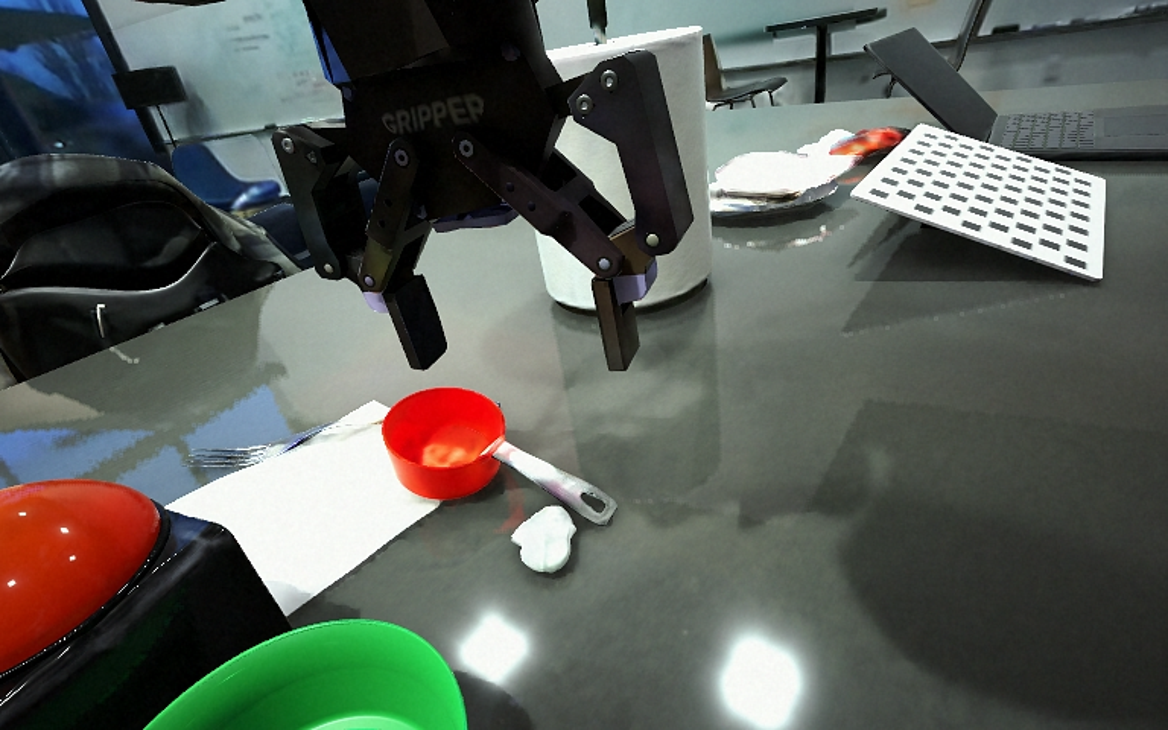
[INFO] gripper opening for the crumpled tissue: 3.2 centimeters.
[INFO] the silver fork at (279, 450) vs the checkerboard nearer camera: The silver fork.
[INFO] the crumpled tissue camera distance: 29.2 centimeters.
